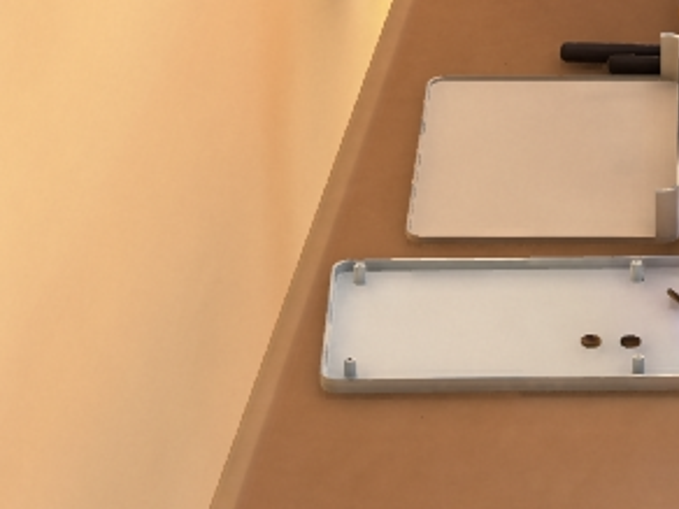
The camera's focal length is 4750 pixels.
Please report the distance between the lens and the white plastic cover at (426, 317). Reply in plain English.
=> Around 196 centimetres.
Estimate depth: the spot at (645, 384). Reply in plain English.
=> The depth is 190 centimetres.
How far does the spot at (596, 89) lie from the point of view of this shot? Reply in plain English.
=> I'd say 217 centimetres.
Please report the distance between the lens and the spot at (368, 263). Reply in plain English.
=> Somewhere near 200 centimetres.
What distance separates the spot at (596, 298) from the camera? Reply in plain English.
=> Approximately 197 centimetres.
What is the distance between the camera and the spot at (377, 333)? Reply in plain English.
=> About 195 centimetres from the camera.
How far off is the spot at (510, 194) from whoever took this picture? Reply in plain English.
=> Maybe 207 centimetres.
